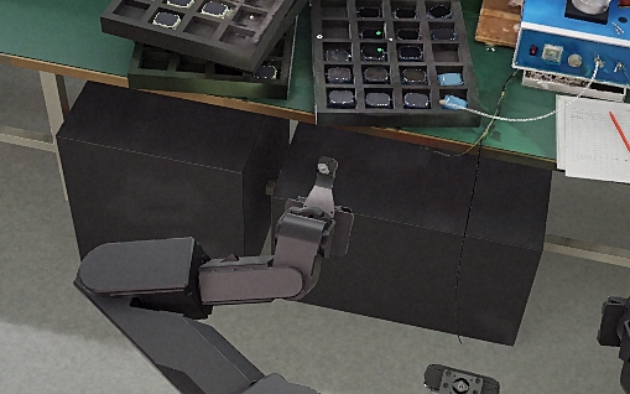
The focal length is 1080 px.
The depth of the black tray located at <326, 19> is 2.22 m.
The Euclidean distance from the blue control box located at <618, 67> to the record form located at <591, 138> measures 0.15 m.
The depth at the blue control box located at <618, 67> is 2.08 m.
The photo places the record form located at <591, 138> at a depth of 2.06 m.
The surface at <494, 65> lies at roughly 2.20 m from the camera.
